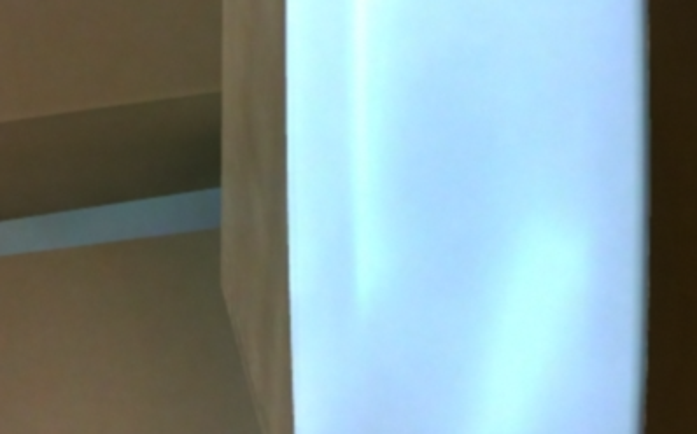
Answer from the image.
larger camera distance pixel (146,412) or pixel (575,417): pixel (146,412)
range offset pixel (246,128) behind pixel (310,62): 42.1cm
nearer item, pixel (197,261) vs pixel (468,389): pixel (468,389)
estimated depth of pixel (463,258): 7.5cm
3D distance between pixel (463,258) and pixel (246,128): 43.1cm
